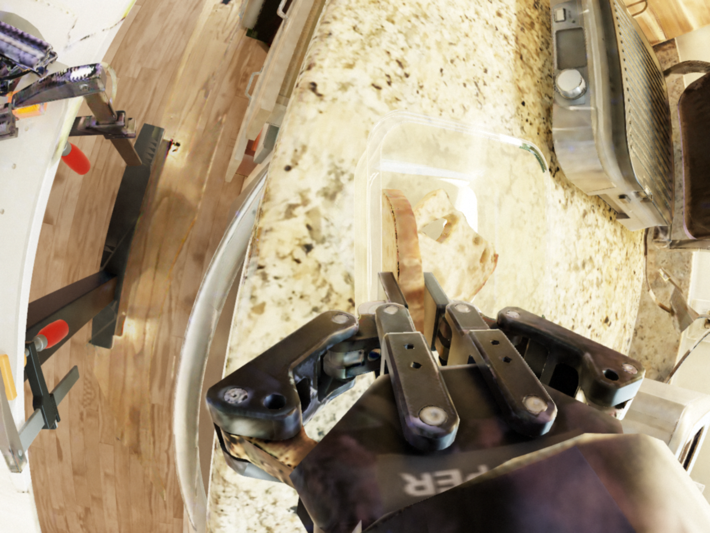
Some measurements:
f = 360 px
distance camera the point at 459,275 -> Approximately 10.5 in
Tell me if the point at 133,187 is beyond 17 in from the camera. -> Yes
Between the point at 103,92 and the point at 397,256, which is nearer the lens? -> The point at 397,256
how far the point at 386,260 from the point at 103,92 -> Approximately 10.7 in
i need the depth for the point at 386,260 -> Approximately 7.2 in
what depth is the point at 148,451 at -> Approximately 38.4 in
